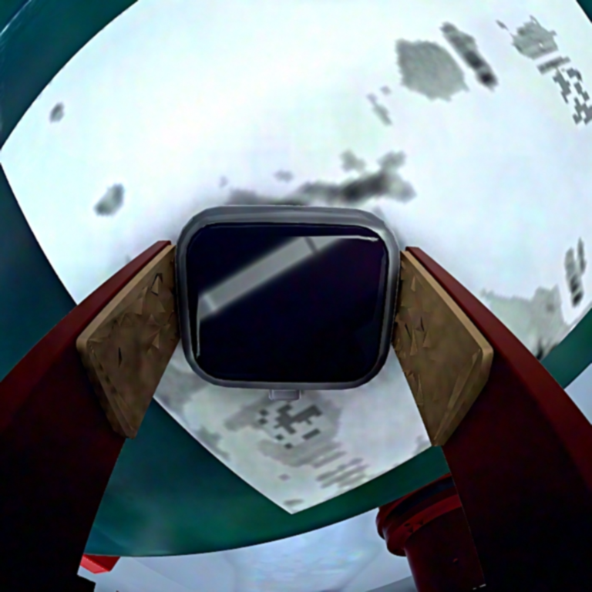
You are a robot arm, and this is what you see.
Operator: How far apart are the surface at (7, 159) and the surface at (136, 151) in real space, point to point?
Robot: Looks like 6.4 centimetres.
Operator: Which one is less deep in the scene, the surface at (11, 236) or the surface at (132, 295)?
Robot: The surface at (132, 295) is nearer.
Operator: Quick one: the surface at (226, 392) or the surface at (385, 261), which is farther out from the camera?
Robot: The surface at (226, 392) is deeper.
